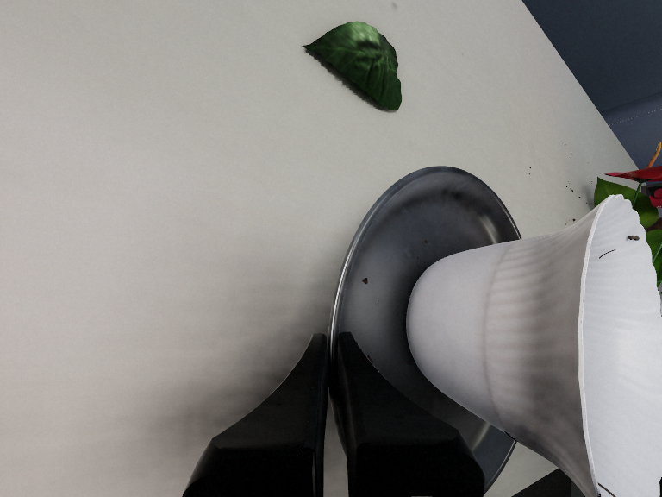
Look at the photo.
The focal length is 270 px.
**Question:** From the gripper's perspective, how far above or below its aim is the white pot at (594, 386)?
**Answer:** down 3.0 centimeters

**Question:** how far forward along the tool axis is the white pot relative to the finger tips
**Answer:** 1.1 centimeters

**Question:** Where's the white pot relative to the claw, left or right?
**Answer:** right

**Question:** What's the distance from my viewpoint to the green leaf at (365, 66)?
**Answer:** 20.3 centimeters

**Question:** wrist camera vertical offset from the gripper's centerline to the green leaf at (365, 66)
**Answer:** up 16.0 centimeters

**Question:** Which way to the green leaf at (365, 66) from the tool tip, left or right?
**Answer:** right

